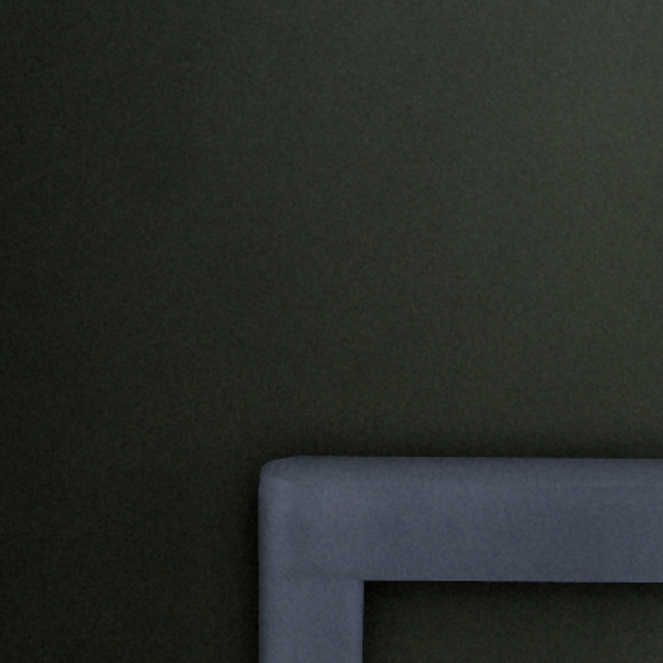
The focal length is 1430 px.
Estimate the real-world distance between pixel (x=112, y=152) and pixel (x=307, y=349). Roughly is fine. 2 cm
Estimate the real-world distance between pixel (x=212, y=256) and pixel (x=484, y=363). Roughly is fine. 2 cm
Estimate how far from the lens pixel (x=19, y=192) is. Roughly is fine. 11 cm
